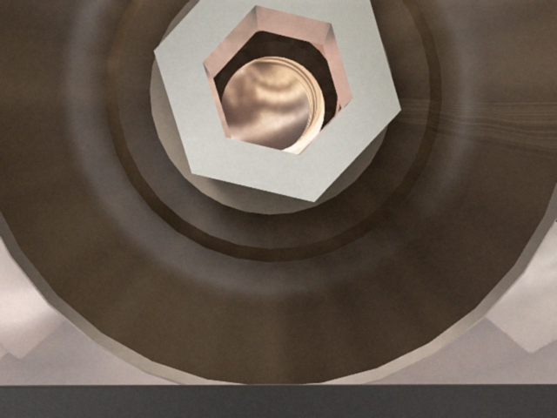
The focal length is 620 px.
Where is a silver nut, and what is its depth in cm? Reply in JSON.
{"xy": [206, 142], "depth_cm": 6.1}
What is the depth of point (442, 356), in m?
0.20
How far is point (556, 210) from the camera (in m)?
0.07
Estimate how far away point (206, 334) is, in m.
0.08
